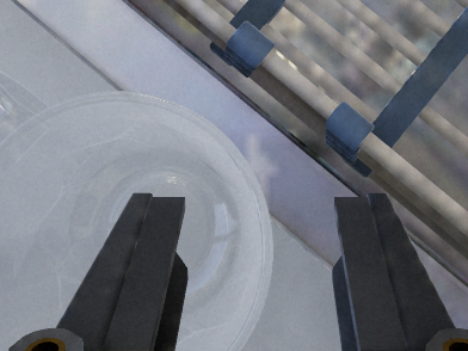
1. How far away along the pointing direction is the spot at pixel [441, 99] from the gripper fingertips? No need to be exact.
roughly 29 centimeters
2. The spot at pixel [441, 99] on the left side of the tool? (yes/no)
no
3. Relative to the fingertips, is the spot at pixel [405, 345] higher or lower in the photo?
lower
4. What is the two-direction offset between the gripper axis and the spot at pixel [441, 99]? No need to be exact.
right: 11 centimeters, then down: 7 centimeters
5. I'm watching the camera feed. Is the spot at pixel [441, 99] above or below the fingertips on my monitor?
above
